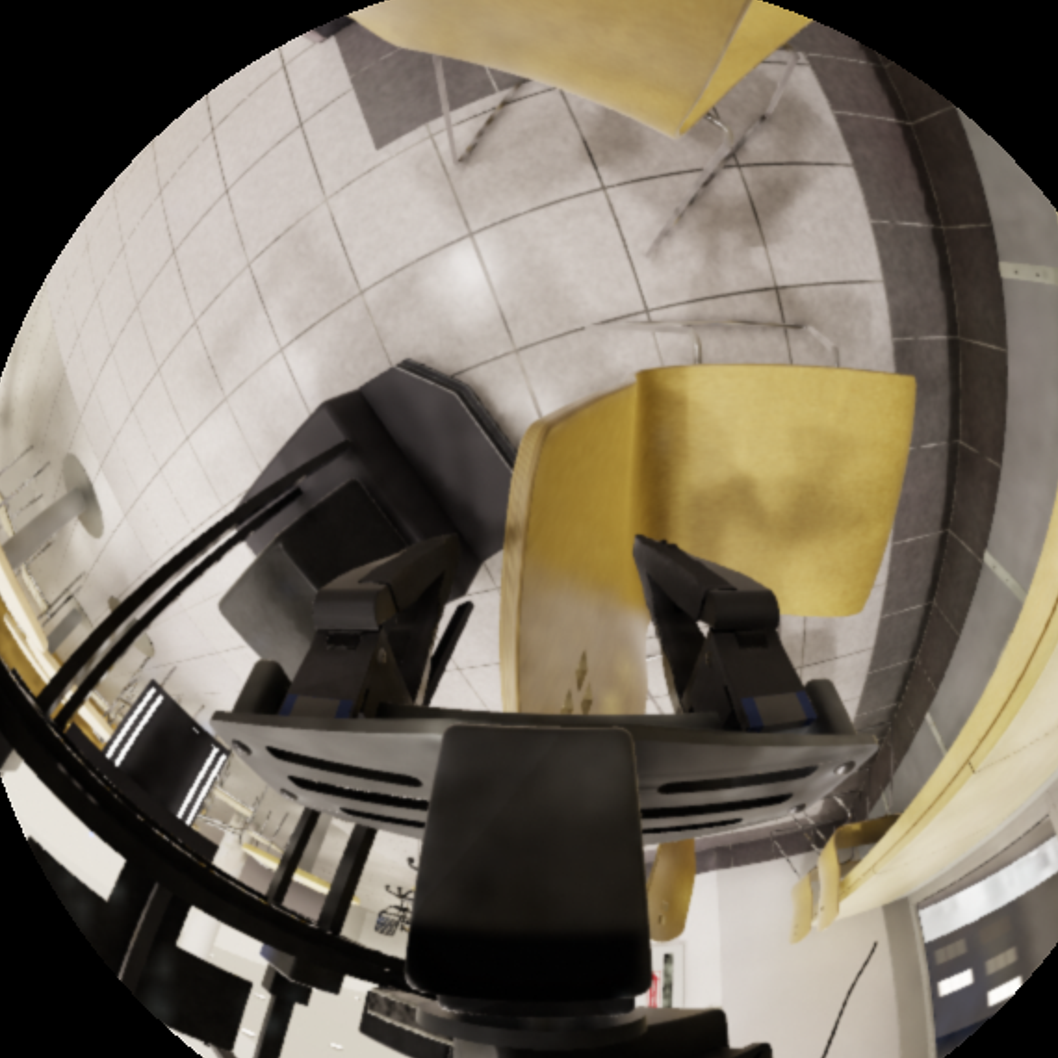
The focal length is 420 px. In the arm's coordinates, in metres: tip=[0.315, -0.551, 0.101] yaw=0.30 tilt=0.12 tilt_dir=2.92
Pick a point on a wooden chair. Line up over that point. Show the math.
Wooden chair: at (773, 477)
Going straight down, the gripper lands at: (546, 524)
Gap right in the image ≈ 0.252 m
Gap up in the image ≈ -0.090 m (measured in the arm's xy plane; from this camera angle, the point appears above the landing spot)
Image right, in the arm's axes = (cos(yaw), sin(yaw)) = (cos(0.30), sin(0.30)) = (0.955, 0.296)
Image up, in the arm's axes = (-sin(yaw), cos(yaw)) = (-0.296, 0.955)
Move = gap right × image right + gap up × image up = 0.252 × (0.955, 0.296) + (-0.090) × (-0.296, 0.955) = (0.267, -0.011) m
New position = tip + move = (0.315, -0.551) + (0.267, -0.011) = (0.582, -0.562) m
Distance to move = √(0.267² + (-0.011)²) = 0.267 m
Lined up to begin with (within 0.02 m)? 0.267 ≥ 0.02, so no
